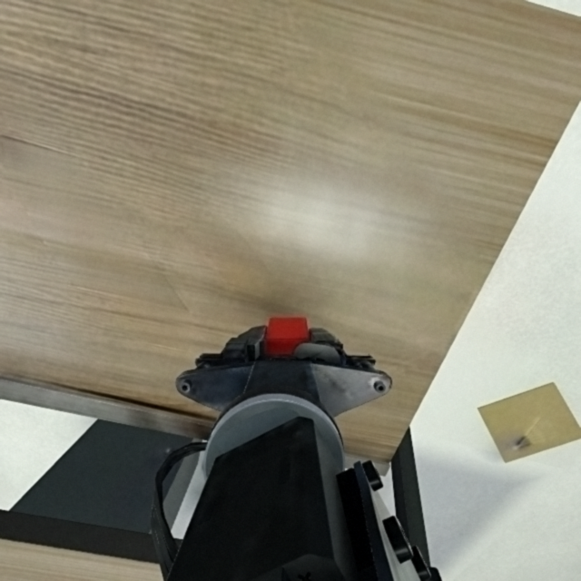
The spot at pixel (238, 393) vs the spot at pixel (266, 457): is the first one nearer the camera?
No
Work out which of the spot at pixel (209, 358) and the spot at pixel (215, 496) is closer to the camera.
The spot at pixel (215, 496)
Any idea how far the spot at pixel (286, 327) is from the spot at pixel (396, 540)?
4.9 inches
